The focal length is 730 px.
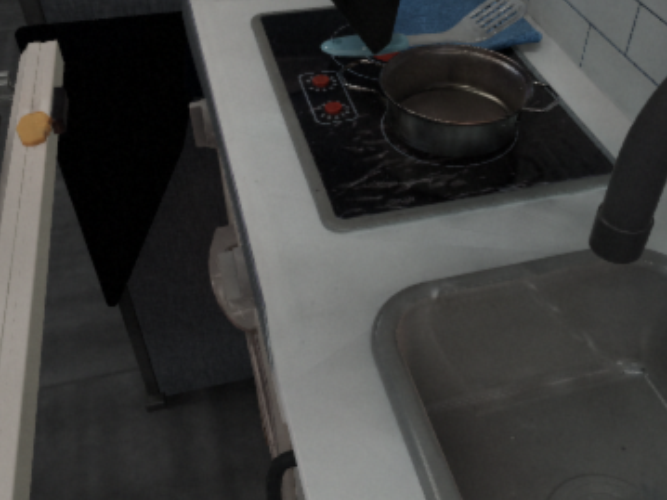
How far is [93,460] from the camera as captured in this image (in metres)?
1.039

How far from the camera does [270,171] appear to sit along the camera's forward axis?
1.501 feet

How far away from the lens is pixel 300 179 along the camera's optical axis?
0.452m

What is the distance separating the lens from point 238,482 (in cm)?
100.5

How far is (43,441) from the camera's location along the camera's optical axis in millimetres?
1064

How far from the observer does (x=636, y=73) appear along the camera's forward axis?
0.481 meters

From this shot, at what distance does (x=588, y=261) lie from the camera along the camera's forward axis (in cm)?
38.5

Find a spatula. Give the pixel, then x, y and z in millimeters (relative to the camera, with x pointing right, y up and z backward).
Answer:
(470, 30), at (86, 134, -445)

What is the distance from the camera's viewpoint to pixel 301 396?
332mm

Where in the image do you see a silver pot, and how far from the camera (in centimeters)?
(459, 99), 50.7 centimeters
